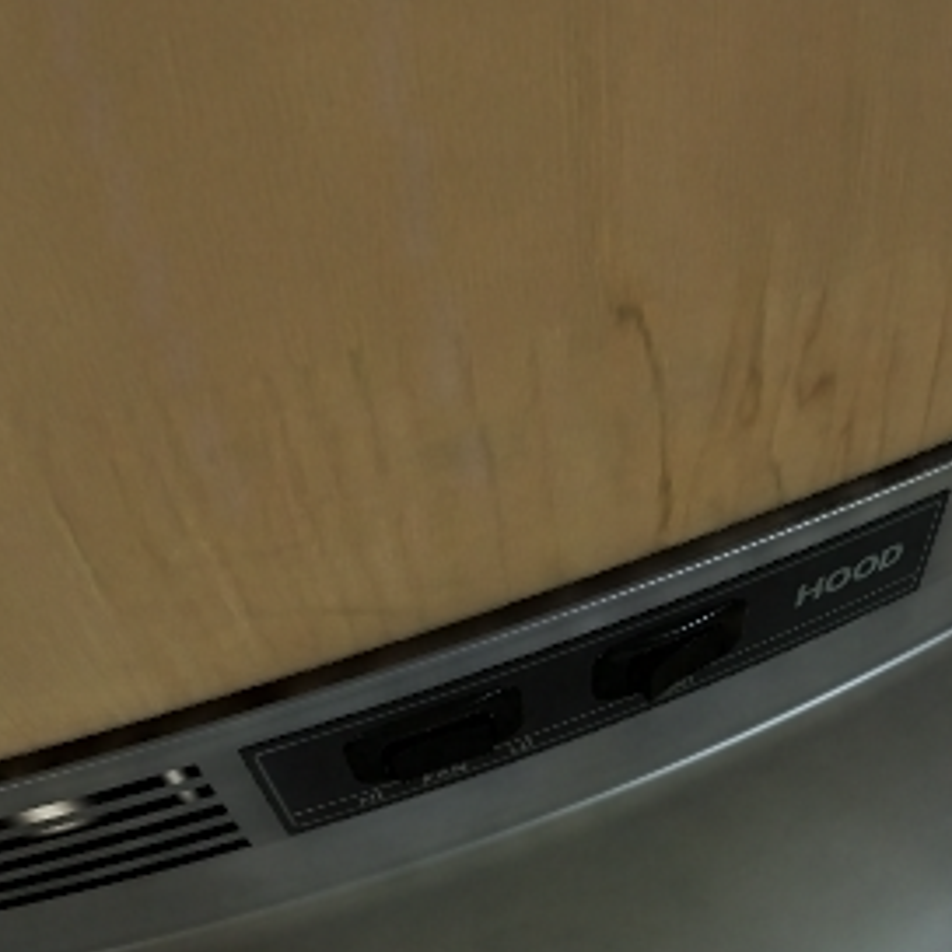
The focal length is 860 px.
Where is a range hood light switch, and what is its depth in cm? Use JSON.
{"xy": [698, 645], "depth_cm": 15.0}
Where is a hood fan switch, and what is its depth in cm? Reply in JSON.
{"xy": [442, 740], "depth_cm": 13.9}
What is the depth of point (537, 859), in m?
0.17
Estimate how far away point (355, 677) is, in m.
0.13
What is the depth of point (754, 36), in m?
0.09
